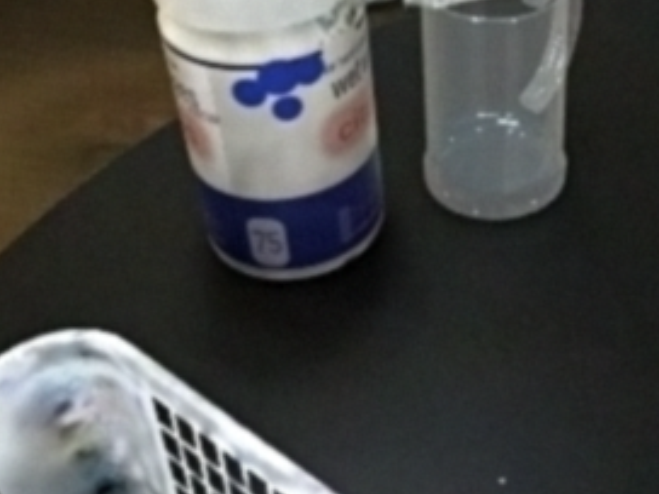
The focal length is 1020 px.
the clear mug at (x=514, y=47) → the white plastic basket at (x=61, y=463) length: 31 centimeters
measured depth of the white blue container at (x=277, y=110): 54 centimeters
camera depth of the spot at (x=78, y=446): 50 centimeters
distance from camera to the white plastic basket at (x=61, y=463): 50 centimeters
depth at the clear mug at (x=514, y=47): 56 centimeters
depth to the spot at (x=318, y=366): 58 centimeters
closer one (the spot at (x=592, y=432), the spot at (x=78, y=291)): the spot at (x=592, y=432)
